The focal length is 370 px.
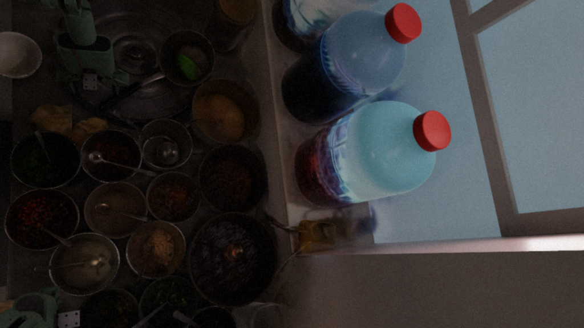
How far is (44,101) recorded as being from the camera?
937 millimetres

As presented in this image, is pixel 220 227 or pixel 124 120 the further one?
pixel 220 227

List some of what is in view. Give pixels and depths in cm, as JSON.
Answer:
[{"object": "yellow-orange sauce pot", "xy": [238, 123], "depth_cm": 113.7}]

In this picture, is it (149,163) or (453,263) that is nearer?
(453,263)

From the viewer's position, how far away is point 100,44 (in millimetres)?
760

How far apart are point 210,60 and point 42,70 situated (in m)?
0.424

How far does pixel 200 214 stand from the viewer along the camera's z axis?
3.459 ft

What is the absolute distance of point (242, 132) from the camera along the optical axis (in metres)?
1.136

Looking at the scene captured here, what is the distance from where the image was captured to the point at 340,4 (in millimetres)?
859

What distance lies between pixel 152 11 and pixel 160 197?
0.551 meters

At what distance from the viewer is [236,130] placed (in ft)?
3.702

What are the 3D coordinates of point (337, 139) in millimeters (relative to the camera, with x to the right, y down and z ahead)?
(98, -54, 808)

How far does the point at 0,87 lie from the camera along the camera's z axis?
1.560 m

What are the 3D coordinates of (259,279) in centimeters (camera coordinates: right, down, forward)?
(-8.7, 31.2, 100.7)

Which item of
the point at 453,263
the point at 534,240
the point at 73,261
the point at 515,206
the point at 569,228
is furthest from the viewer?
the point at 73,261

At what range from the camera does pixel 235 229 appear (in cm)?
104.9

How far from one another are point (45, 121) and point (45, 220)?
9.54 inches

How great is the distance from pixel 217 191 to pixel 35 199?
42.8 centimetres
